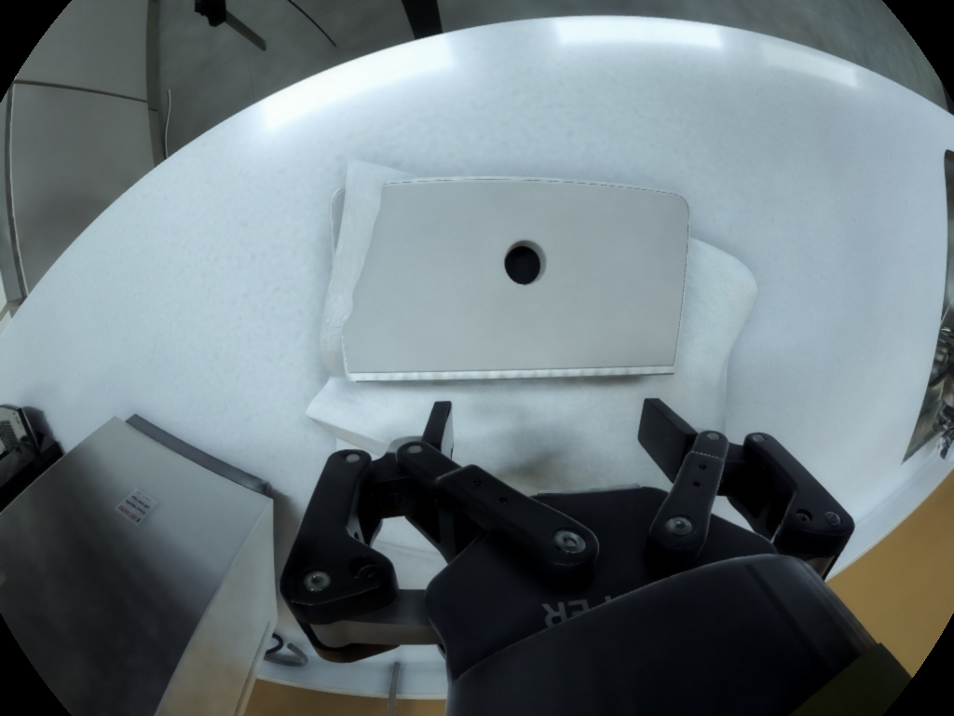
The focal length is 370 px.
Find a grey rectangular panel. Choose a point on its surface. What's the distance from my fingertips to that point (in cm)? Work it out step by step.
Where the fingertips would meet: pixel (545, 408), depth ~ 16.7 cm
Grey rectangular panel: pixel (525, 276), depth ~ 17.9 cm
Ahead = object depth - fingertip depth = 17.9 - 16.7 = 1.2 cm
Right of the fingertips ~ -0.7 cm
Down from the fingertips ~ -6.3 cm
Total distance = sqrt(ahead**2 + right**2 + down**2) = sqrt(1.2**2 + (-0.7)**2 + (-6.3)**2) = 6.5 cm
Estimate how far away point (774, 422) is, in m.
0.241
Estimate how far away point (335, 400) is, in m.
0.198
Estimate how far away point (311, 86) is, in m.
0.159
